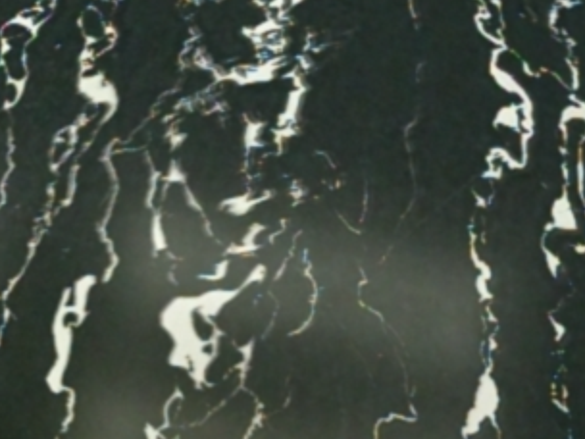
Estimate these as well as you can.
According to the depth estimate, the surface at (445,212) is 27.8 centimetres from the camera.
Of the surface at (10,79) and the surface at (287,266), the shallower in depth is the surface at (287,266).
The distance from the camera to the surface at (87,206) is 26.5 centimetres.
